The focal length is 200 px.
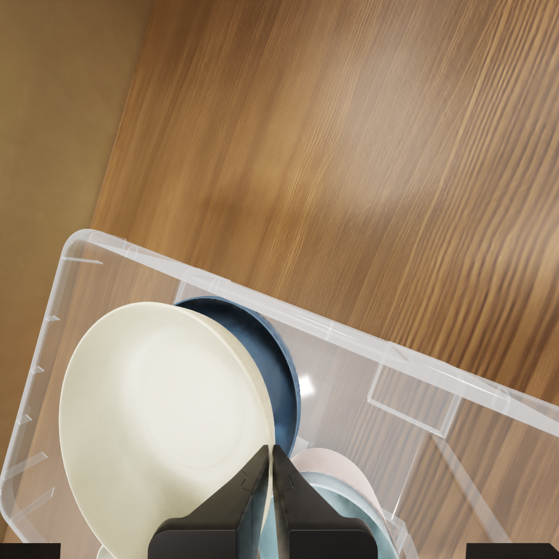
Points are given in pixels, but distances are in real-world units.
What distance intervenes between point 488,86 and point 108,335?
449 mm

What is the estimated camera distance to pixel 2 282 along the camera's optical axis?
0.290 metres

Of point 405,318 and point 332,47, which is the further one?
point 332,47

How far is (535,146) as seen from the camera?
19.4cm

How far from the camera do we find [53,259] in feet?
1.090

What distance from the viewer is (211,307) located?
25.1cm

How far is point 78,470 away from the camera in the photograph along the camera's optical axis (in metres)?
0.180

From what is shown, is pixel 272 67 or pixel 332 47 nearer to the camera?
pixel 332 47

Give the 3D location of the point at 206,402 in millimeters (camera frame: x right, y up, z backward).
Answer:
(-69, -115, -189)

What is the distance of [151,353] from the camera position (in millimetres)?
210

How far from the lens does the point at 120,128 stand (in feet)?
1.172

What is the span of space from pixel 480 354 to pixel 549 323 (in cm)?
6.2

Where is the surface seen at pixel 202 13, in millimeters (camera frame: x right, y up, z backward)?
(-121, 415, -316)

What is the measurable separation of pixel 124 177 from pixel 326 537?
479mm

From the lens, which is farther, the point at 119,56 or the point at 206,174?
the point at 119,56

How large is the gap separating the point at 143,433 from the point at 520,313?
0.389 metres

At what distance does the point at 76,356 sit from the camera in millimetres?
180
